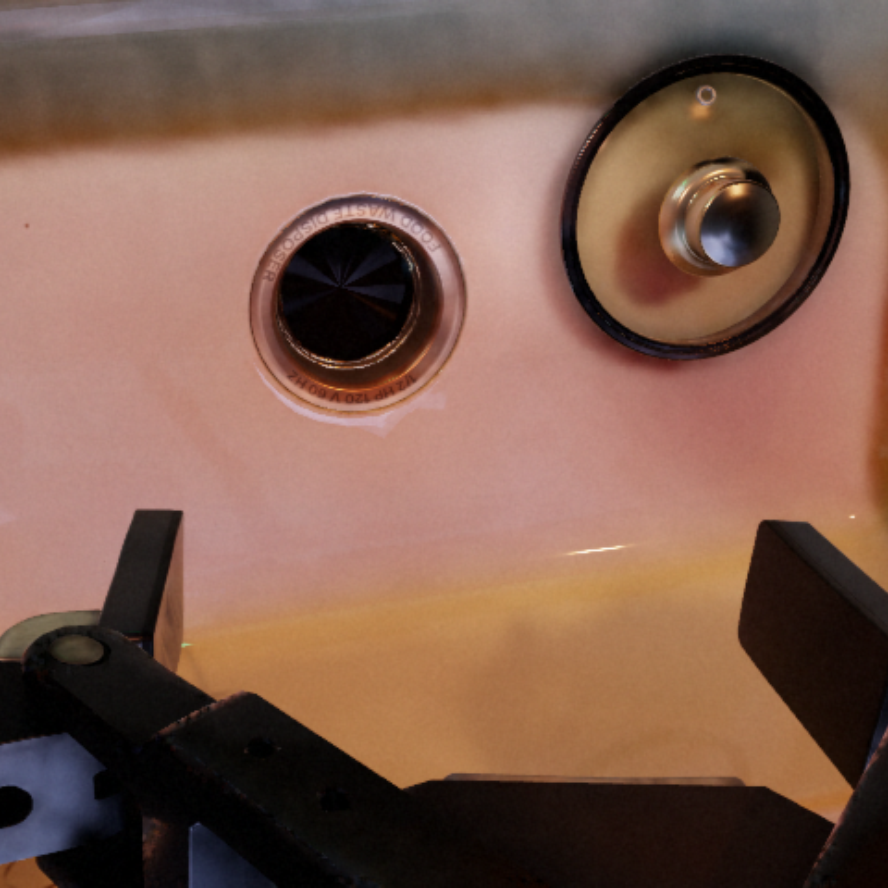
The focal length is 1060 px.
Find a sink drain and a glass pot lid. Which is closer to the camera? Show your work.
Sink drain: pixel (394, 300), depth ≈ 60.5 cm
Glass pot lid: pixel (720, 222), depth ≈ 50.6 cm
Compare the depths: 50.6 < 60.5
Answer: glass pot lid
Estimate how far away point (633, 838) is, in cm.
9.2
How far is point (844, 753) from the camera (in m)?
0.135
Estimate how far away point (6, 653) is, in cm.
12.1
